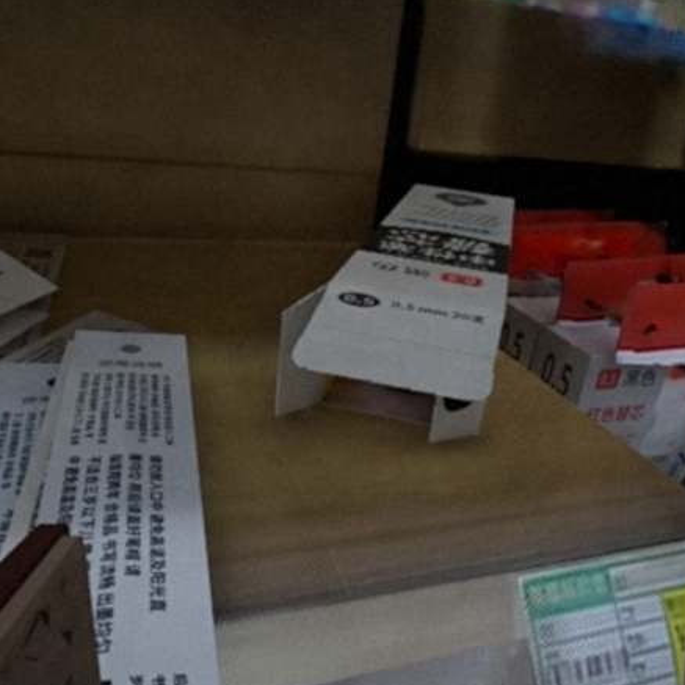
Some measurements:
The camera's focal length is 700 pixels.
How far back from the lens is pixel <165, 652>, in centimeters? 12.2 cm
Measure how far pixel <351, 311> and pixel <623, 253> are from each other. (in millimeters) 264 mm
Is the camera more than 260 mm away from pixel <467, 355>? No
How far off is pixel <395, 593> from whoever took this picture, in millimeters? 155 mm
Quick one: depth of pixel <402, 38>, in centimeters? 41.1 cm
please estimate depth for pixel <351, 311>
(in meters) 0.204 m
